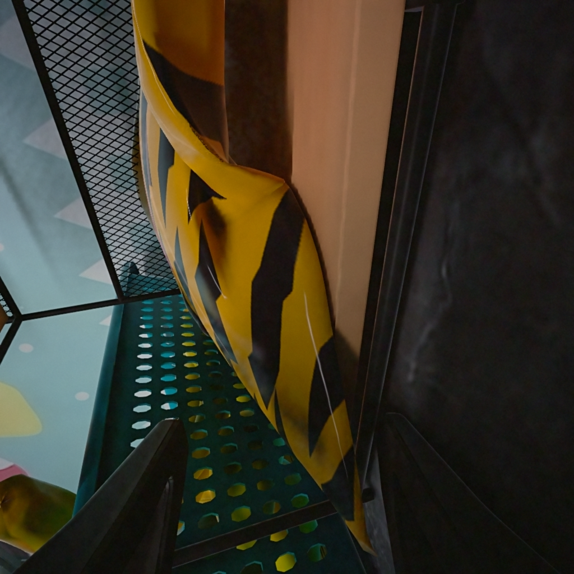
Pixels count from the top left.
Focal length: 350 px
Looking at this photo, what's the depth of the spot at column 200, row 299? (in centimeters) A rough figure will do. 11 cm or so.
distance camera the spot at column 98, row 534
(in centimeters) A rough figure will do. Depth: 6 cm.
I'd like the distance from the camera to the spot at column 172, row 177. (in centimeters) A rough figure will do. The camera is 10 cm from the spot at column 172, row 177.
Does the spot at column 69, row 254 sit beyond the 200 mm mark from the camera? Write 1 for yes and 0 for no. 1
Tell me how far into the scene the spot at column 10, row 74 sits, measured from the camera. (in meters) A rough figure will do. Roughly 0.24 m from the viewpoint.
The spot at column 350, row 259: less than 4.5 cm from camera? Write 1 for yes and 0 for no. 0
